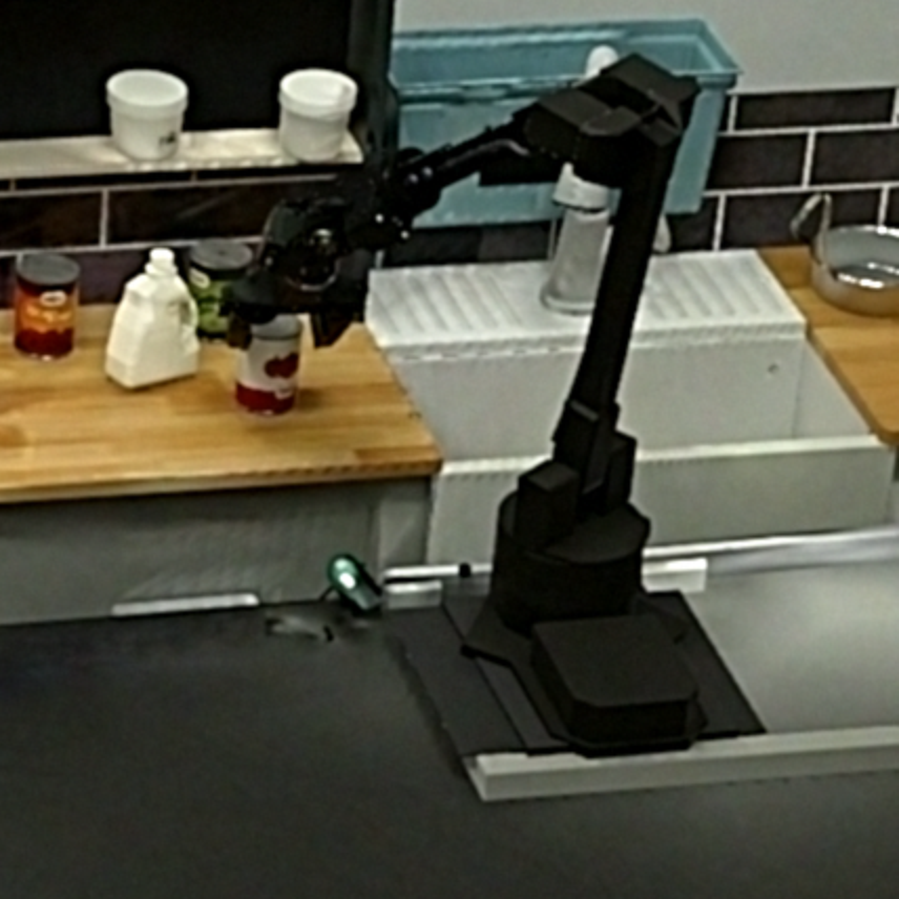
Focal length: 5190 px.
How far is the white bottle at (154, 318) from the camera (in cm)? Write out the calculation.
Actual span ≈ 7.3 cm
Edge pixels: (150, 384), (157, 281)
Apparent span = sqrt((157 - 150)^2 + (384 - 281)^2) = 103 px
Depth = focal length * actual span / apparent span = 5190 * 7.3 / 103 = 367.8 cm
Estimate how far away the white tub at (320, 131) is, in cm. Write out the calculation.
Actual span ≈ 6.5 cm
Edge pixels: (318, 71), (318, 161)
Apparent span = 161 - 71 = 90 px
Depth = focal length * actual span / apparent span = 5190 * 6.5 / 90 = 374.8 cm
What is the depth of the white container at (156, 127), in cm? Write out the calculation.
Actual span ≈ 6.5 cm
Edge pixels: (147, 71), (147, 161)
Apparent span = 161 - 71 = 90 px
Depth = focal length * actual span / apparent span = 5190 * 6.5 / 90 = 374.8 cm
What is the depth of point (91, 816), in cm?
314.1
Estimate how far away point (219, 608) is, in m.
3.37
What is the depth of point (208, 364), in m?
3.60
